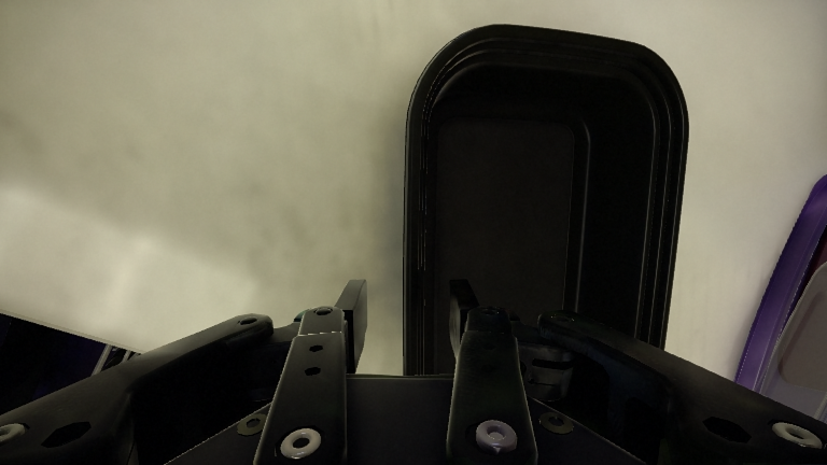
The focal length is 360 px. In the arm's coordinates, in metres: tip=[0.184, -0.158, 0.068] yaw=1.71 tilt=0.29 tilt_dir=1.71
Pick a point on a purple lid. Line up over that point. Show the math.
Purple lid: pixel (776, 315)
Spot straight below the gripper: (407, 299)
Gap right in the picture ~ 0.319 m
Gap up in the picture ~ -0.059 m
Picture right, in the arm's axes = (cos(yaw), sin(yaw)) = (cos(1.71), sin(1.71)) = (-0.139, 0.990)
Picture up, in the arm's axes = (-sin(yaw), cos(yaw)) = (-0.990, -0.139)
Move = gap right * picture right + gap up * picture up = 0.319 * (-0.139, 0.990) + (-0.059) * (-0.990, -0.139) = (0.014, 0.324) m
New position = tip + move = (0.184, -0.158) + (0.014, 0.324) = (0.198, 0.166) m
Distance to move = sqrt(0.014**2 + 0.324**2) = 0.324 m
Lined up to begin with (within 0.02 m)? 0.324 >= 0.02, so no
